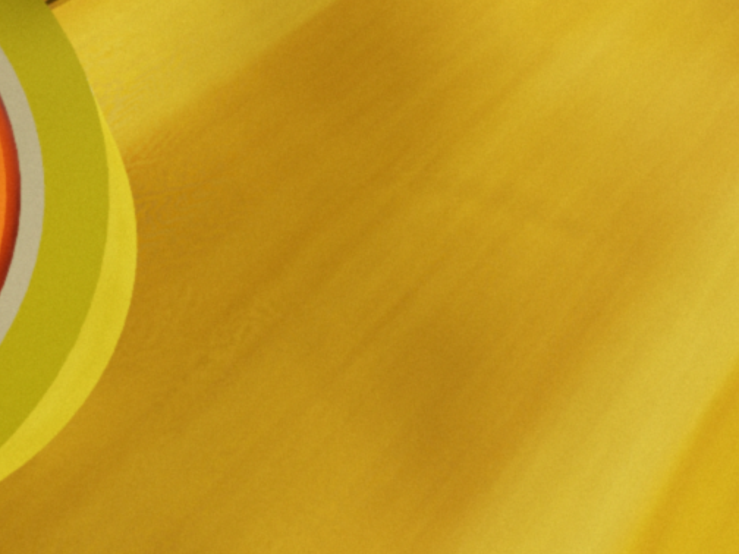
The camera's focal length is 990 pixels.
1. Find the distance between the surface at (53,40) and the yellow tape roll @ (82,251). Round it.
0.03 metres
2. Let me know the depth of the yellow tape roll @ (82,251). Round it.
0.14 metres
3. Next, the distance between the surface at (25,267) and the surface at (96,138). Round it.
0.02 metres
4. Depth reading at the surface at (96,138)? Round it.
0.14 metres
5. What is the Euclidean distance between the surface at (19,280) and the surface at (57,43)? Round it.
0.03 metres
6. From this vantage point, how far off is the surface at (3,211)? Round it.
0.14 metres
